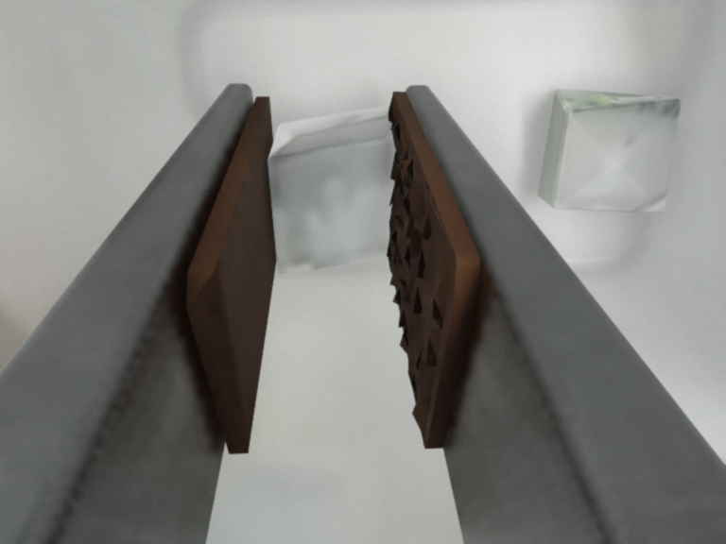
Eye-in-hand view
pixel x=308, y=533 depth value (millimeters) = 69
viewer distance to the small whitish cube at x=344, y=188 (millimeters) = 74
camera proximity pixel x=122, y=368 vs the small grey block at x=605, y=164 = pixel x=122, y=368
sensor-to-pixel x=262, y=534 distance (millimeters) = 69
